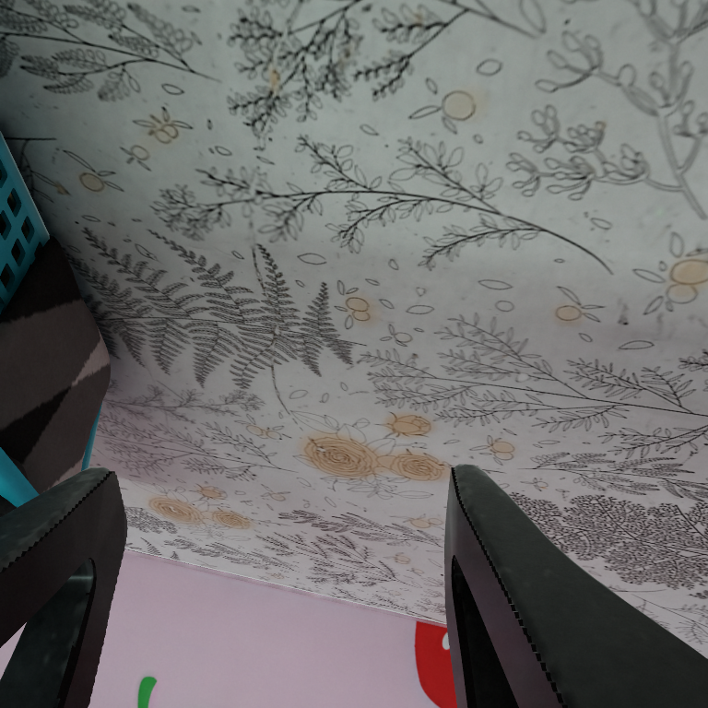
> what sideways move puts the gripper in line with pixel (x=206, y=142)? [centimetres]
left 4 cm
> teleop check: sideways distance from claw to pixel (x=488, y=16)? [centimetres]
right 4 cm
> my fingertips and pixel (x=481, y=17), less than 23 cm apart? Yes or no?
yes
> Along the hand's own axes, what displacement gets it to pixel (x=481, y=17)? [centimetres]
right 4 cm, up 6 cm and forward 11 cm
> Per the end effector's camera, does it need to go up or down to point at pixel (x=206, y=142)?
up
